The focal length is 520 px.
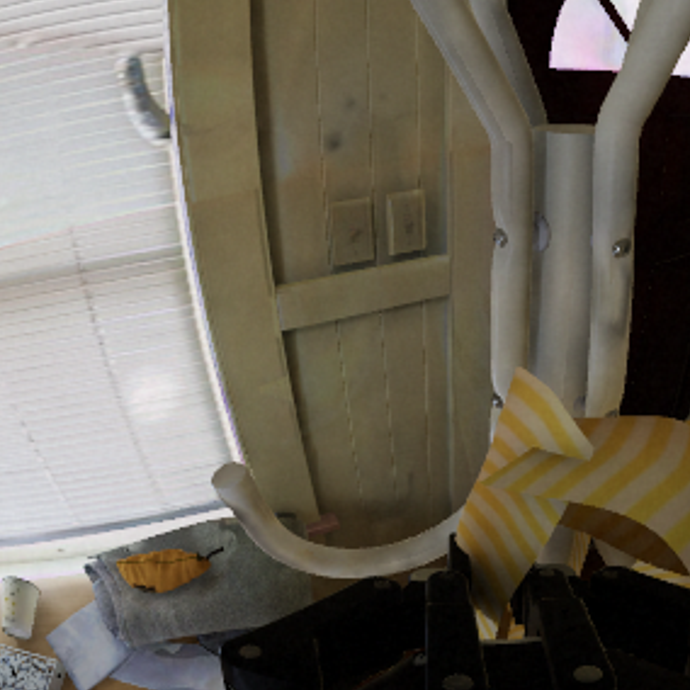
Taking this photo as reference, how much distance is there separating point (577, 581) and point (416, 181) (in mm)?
794

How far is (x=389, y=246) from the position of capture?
88.7 centimetres

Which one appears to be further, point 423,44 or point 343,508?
point 343,508

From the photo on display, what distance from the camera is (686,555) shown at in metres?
0.08

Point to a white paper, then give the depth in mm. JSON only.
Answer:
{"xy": [198, 681], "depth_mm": 760}

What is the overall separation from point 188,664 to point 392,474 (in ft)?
1.98

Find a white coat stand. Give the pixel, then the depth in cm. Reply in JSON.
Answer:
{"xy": [545, 297], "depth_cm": 20.4}

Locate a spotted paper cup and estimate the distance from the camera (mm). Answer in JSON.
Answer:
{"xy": [13, 603], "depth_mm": 817}

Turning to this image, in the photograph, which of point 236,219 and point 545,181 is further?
point 236,219

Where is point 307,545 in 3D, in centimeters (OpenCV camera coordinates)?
(-2.2, 10.3, 25.8)

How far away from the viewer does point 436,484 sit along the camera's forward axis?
1223mm

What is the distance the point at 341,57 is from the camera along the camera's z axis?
2.335 ft

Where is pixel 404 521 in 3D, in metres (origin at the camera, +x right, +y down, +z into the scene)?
(0.133, 0.441, 1.252)

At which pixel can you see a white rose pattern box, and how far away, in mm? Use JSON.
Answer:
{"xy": [27, 666], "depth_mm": 759}

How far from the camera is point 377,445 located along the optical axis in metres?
1.10

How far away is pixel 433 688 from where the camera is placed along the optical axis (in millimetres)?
86

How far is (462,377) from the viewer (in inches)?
41.72

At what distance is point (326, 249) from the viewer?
0.86m

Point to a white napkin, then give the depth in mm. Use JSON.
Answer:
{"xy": [76, 635], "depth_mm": 833}

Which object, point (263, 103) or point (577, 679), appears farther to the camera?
point (263, 103)

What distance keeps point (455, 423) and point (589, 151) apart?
0.99 m
